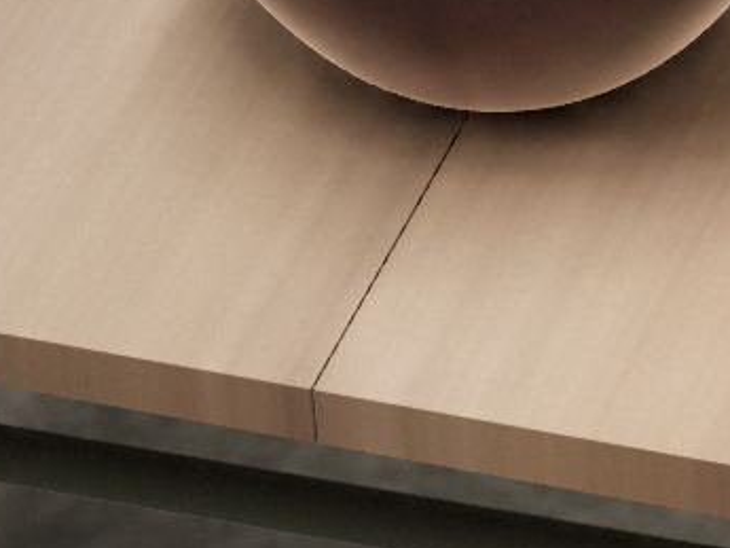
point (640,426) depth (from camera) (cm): 152
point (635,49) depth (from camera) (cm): 158
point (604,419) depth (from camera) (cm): 153
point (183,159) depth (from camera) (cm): 160
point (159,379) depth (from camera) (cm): 155
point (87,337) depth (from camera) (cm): 156
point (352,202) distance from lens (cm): 158
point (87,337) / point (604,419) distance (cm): 10
